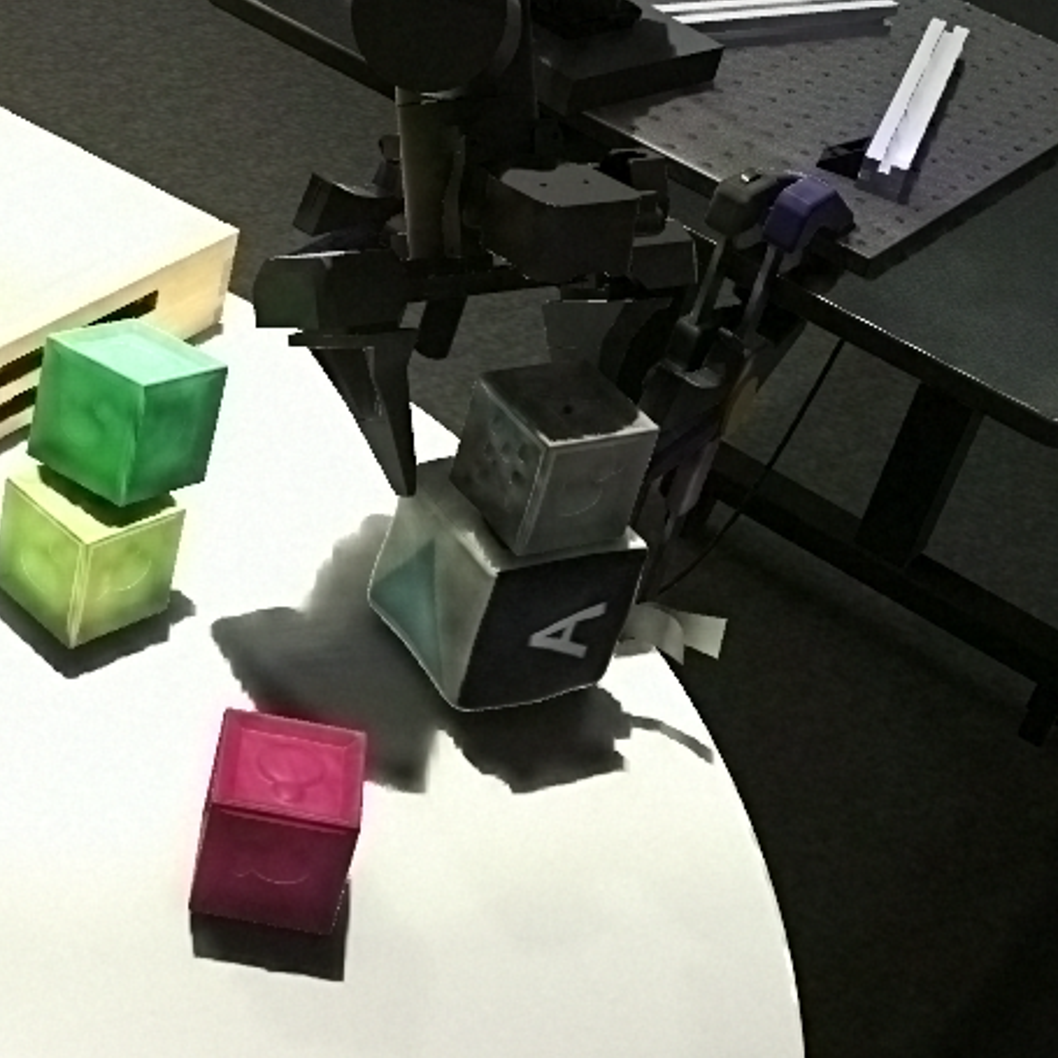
The true width of the grey block at (559, 459) is 7.4 cm.
In reality, the green block at (145, 398) is 7.5 cm wide.
